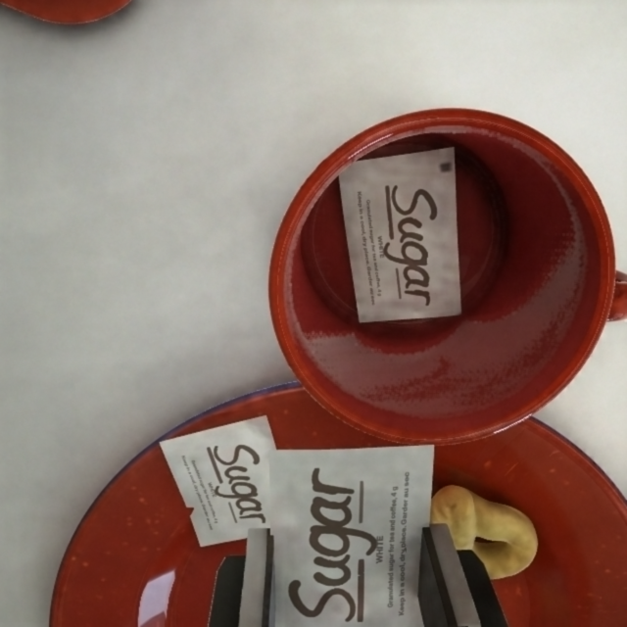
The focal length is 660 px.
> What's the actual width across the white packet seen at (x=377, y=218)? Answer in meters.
Approx. 0.040 meters
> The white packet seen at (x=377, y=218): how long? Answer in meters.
Approx. 0.062 meters
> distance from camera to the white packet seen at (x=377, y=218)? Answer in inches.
Approx. 9.3 inches
